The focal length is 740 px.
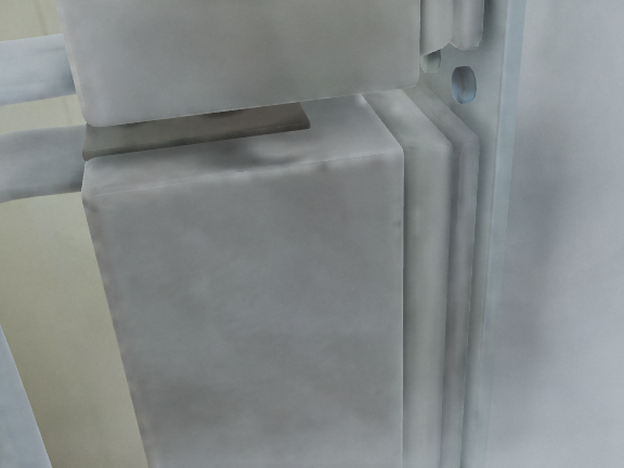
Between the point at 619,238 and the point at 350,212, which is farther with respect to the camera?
the point at 619,238

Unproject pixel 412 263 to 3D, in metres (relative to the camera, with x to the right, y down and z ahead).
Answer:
(0.025, 0.008, 0.188)

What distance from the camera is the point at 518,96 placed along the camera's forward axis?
0.161 m

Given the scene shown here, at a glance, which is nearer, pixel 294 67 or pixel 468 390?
pixel 294 67

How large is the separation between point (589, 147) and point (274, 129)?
0.241ft

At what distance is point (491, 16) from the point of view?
0.159 m

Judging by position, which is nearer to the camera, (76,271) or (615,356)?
(615,356)

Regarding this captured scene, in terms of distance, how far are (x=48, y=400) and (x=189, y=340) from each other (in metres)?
1.019

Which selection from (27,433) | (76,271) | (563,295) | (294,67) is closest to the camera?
(294,67)

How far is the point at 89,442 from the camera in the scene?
1158 millimetres

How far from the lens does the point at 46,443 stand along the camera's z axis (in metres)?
1.140

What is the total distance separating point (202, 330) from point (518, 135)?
0.085 m

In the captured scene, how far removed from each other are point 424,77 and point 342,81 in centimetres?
6.4

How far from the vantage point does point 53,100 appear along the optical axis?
2.920ft

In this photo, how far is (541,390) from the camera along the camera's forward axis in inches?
8.23

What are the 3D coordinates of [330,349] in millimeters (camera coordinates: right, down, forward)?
(5, 29, 185)

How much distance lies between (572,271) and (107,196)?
11.6 centimetres

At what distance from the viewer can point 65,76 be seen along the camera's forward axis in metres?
0.155

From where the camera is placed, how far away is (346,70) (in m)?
0.151

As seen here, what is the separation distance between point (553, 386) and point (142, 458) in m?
1.093

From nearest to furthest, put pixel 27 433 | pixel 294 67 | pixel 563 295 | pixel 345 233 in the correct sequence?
pixel 294 67, pixel 345 233, pixel 563 295, pixel 27 433

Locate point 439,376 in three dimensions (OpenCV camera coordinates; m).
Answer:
(0.037, 0.041, 0.212)

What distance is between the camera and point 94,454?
1.172m
